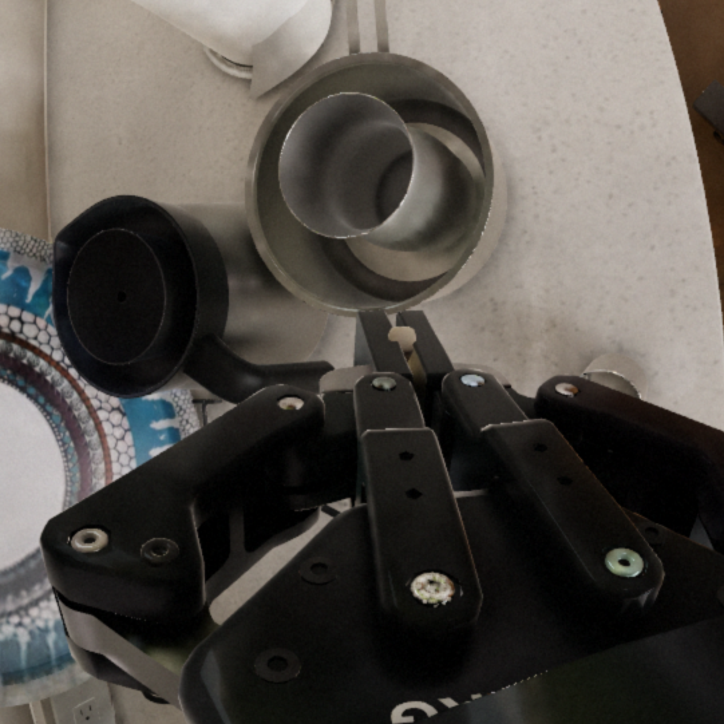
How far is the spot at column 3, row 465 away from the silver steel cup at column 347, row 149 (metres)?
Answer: 0.377m.
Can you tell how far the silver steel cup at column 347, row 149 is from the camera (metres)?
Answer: 0.423m.
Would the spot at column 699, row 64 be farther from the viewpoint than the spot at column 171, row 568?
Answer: Yes.
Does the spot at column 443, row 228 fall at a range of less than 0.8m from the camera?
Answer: Yes.
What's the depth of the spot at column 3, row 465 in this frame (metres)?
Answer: 0.490m.
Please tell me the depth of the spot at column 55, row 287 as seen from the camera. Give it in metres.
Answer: 0.425m.
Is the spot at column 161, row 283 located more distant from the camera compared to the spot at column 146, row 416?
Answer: No.
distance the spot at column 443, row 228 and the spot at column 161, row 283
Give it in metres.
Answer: 0.185m.
